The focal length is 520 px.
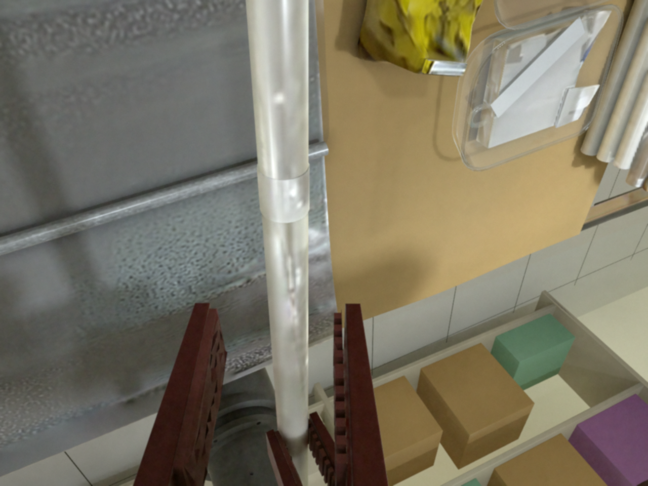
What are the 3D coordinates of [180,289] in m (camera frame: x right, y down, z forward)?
(-0.103, 0.034, 0.371)

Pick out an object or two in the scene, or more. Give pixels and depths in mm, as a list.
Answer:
- thin grey rod (13, 244): 286 mm
- long white tube (285, 19): 120 mm

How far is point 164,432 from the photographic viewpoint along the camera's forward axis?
10.7cm

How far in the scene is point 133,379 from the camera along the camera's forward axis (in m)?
0.405

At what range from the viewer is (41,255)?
30.9 cm

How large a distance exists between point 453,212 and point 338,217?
11.9 cm

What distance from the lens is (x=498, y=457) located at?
6.113 feet

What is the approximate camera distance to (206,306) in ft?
0.438

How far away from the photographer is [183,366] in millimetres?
119

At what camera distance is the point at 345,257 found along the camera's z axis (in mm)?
431

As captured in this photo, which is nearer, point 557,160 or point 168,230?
point 168,230

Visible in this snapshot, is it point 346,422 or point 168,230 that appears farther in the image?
point 168,230

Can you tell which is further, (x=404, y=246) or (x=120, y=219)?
(x=404, y=246)

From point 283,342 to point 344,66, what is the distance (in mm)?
197

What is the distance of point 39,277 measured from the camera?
1.038 ft

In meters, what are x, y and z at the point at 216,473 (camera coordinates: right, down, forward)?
(-0.141, 0.303, 0.680)

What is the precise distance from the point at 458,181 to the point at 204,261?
0.220 meters
